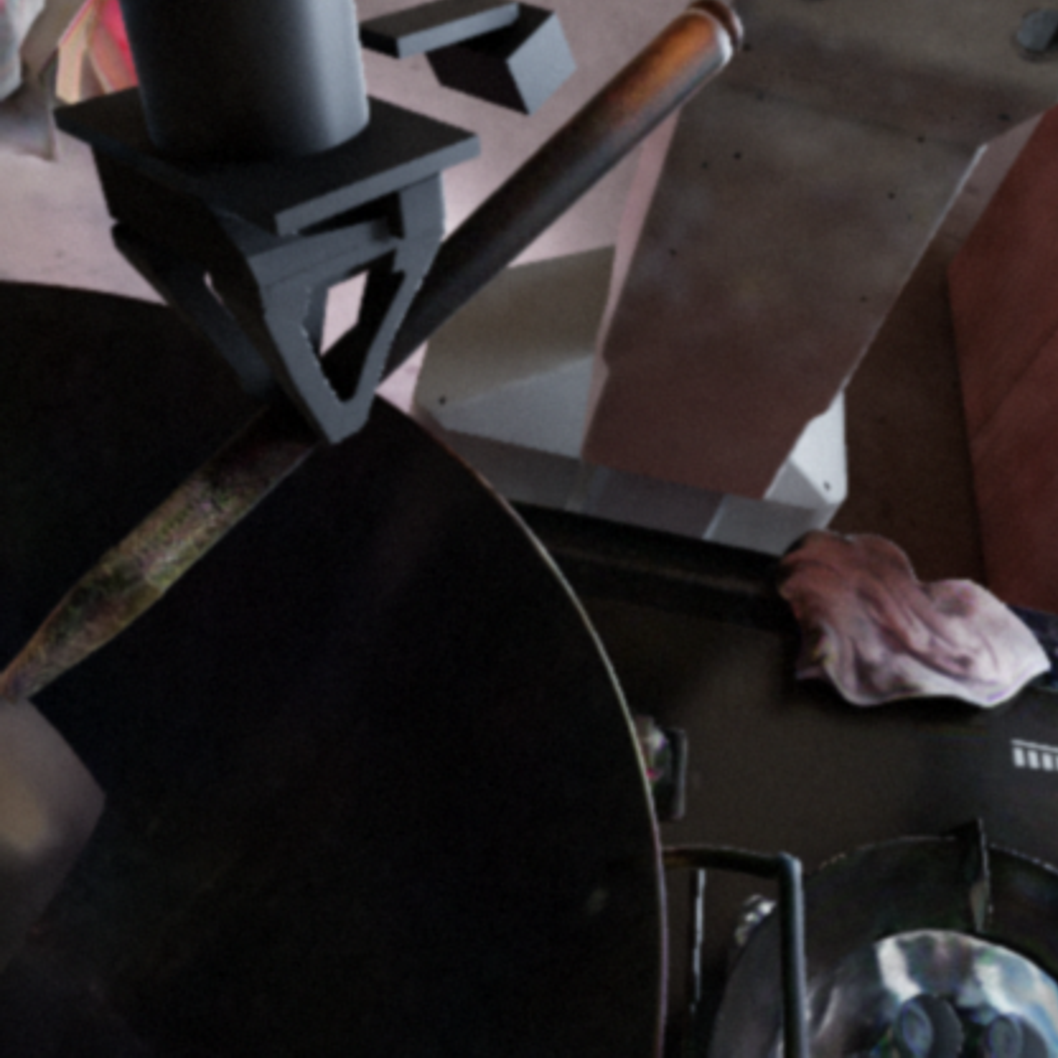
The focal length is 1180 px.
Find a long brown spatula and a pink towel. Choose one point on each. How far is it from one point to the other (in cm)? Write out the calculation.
Long brown spatula: pixel (151, 553), depth ≈ 33.8 cm
Pink towel: pixel (975, 642), depth ≈ 65.0 cm
Difference in the image plane ≈ 33.5 cm
Depth difference = 65.0 − 33.8 = 31.2 cm
Straight-line distance = √(difference in the image plane² + depth difference²) = √(33.5² + 31.2²) = 45.8 cm
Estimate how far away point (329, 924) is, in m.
0.418
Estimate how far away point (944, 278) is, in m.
2.145
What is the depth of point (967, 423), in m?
1.909
